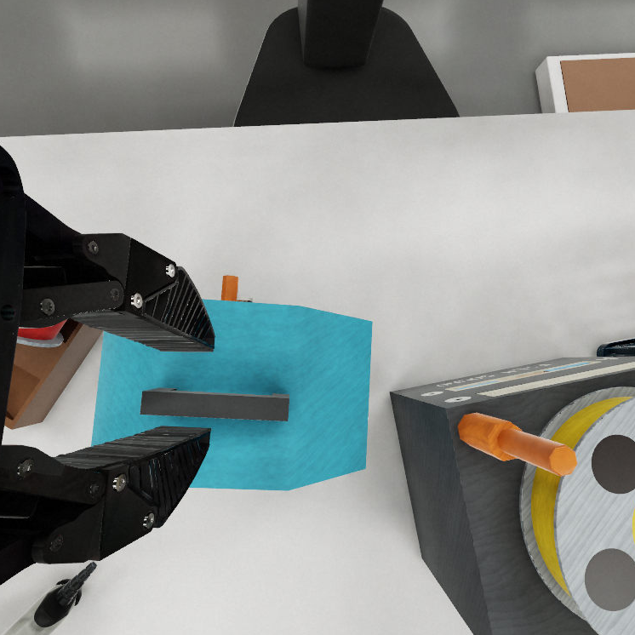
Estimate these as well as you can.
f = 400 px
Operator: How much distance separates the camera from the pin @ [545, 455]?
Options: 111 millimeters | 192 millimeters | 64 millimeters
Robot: 192 millimeters
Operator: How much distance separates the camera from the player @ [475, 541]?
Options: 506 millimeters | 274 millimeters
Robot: 274 millimeters
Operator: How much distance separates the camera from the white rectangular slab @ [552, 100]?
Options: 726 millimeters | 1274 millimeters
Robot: 1274 millimeters
